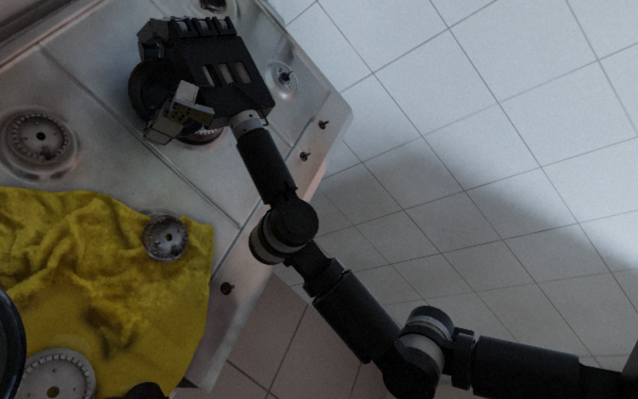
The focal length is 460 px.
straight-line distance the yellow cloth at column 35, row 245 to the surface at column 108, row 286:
10.8 cm
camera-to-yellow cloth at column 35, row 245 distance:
57.3 cm
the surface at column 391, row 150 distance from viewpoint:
120.9 cm
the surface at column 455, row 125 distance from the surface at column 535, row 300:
69.4 cm
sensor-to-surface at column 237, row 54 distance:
64.9 cm
